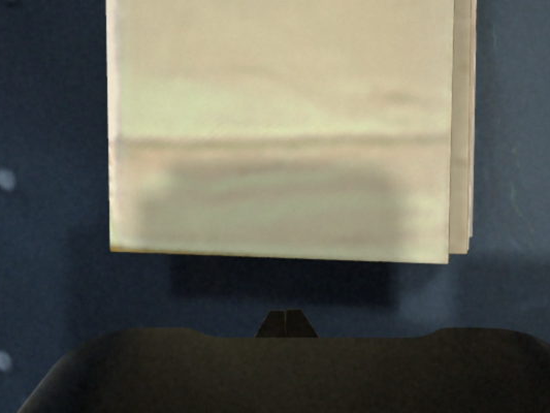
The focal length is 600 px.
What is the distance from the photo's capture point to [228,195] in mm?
154

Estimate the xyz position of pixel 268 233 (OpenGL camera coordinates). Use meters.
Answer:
(-0.002, -0.007, -0.152)

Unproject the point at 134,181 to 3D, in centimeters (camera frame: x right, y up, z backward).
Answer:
(-3.8, 0.7, -16.1)

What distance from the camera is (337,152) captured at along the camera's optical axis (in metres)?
0.146

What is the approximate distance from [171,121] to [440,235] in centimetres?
7.4

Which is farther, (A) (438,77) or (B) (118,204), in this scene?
(B) (118,204)

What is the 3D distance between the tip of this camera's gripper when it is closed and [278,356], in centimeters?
11.8

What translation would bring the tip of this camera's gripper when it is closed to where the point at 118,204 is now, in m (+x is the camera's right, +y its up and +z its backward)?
(-0.045, 0.032, -0.004)

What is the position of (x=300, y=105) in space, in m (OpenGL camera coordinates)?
(0.006, 0.025, -0.148)

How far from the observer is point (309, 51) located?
146mm

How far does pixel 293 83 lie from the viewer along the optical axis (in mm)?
148

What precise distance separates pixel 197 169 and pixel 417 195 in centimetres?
5.6

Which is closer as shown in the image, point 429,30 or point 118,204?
point 429,30

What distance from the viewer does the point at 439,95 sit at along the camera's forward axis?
0.454ft

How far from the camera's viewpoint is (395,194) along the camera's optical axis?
0.143 metres

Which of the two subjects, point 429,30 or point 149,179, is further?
point 149,179

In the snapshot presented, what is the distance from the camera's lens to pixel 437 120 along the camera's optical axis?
13.9 centimetres

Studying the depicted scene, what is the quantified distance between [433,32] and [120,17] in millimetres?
82

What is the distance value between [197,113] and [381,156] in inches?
1.92

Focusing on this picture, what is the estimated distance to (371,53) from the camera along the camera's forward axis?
0.466 feet

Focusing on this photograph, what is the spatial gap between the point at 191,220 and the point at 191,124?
0.025m

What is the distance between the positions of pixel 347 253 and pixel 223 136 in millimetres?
43

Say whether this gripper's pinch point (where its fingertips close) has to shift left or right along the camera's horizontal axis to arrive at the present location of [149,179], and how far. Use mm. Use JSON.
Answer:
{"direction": "left", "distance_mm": 36}

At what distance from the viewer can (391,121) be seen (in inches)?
5.58
